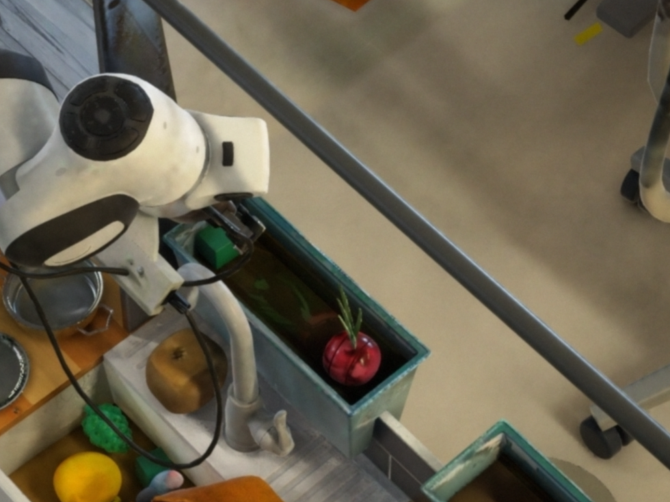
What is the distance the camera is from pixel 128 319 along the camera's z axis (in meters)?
2.038

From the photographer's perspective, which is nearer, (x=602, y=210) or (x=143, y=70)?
(x=143, y=70)

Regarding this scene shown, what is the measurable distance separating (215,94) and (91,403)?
1.239m

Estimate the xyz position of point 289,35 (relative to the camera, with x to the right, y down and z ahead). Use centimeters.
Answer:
(-6.7, -31.9, 303.6)

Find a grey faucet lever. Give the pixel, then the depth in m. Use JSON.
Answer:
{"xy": [279, 435], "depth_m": 1.910}

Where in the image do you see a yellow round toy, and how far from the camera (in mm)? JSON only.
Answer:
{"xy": [79, 481], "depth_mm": 2003}

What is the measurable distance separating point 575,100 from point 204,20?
562 millimetres

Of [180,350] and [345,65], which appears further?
[345,65]

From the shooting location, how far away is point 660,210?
2.329 m

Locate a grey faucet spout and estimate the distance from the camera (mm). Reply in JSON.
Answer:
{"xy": [234, 317], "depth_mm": 1826}

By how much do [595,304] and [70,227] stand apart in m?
1.302

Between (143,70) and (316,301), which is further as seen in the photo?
(316,301)

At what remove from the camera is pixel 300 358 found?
1.892m

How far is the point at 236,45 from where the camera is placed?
3025 mm

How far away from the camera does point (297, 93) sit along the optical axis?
9.753 ft

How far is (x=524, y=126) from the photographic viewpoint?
2.937 metres

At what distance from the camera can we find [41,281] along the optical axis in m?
2.093

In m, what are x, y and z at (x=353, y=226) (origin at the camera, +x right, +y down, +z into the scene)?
(0.026, -0.034, 2.838)

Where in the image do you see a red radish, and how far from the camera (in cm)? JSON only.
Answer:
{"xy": [345, 352], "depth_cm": 184.5}

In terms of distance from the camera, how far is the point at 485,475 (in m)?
1.818

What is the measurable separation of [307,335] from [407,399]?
791 mm
